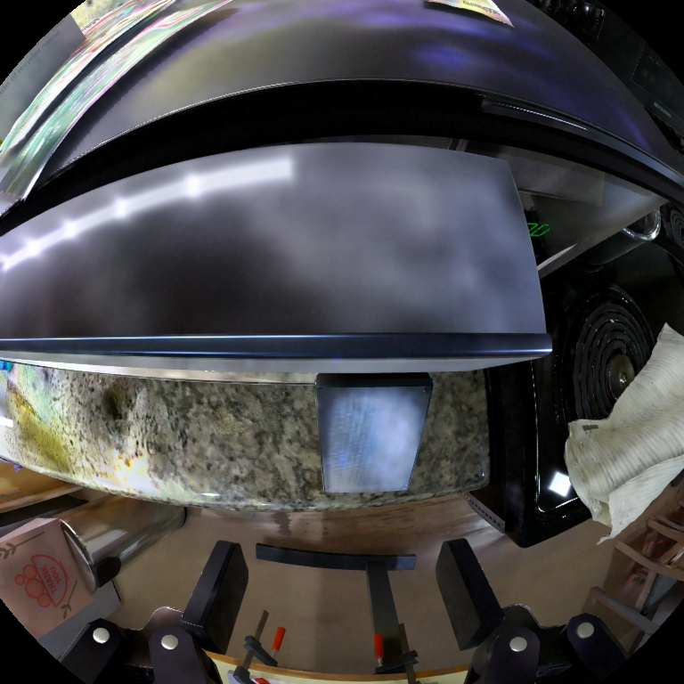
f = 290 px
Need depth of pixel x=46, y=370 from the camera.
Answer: approx. 324 mm
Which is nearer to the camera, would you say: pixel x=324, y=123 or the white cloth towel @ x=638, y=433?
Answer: pixel x=324, y=123
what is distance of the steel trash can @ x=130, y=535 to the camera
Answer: approx. 682 mm
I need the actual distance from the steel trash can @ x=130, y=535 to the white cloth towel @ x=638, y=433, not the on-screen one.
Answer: approx. 1309 mm
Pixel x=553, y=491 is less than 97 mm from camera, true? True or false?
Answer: false
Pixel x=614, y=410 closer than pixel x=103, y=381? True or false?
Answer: true
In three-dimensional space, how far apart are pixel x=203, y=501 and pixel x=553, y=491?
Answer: approx. 412 mm
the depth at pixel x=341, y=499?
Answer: approx. 297 mm
